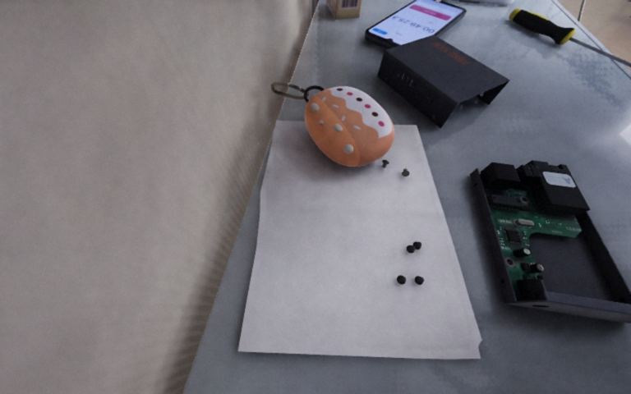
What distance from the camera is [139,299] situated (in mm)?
90

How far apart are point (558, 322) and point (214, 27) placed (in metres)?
0.256

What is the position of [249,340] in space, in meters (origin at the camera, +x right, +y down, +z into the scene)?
(-0.035, 0.075, 0.108)

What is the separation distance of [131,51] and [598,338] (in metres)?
0.261

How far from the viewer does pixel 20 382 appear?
5.5 cm

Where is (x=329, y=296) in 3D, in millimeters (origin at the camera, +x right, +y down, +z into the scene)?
(8, 58, 121)

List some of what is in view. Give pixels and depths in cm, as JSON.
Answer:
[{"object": "orange earphone case", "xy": [342, 134], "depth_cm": 14.4}, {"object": "dark grey metal cover", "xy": [431, 69], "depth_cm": 19.5}, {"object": "white paper", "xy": [366, 210], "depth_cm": 14.8}, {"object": "green circuit board", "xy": [518, 217], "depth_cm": 14.5}, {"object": "dark grey bottom case", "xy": [589, 268], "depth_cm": 13.3}]

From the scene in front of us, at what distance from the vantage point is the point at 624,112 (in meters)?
0.212

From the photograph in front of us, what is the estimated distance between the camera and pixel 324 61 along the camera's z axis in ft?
0.803

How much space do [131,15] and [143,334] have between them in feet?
0.422

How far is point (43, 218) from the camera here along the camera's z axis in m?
0.055

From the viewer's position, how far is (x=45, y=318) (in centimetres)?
5.9

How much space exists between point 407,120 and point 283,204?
14.6cm

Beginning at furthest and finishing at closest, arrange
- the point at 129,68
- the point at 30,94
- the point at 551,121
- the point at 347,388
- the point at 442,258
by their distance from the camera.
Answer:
the point at 551,121 > the point at 442,258 > the point at 347,388 > the point at 129,68 > the point at 30,94

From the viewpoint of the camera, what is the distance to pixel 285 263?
0.129m

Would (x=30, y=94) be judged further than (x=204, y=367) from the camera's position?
No

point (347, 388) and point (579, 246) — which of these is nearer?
point (347, 388)

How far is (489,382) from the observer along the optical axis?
105 millimetres
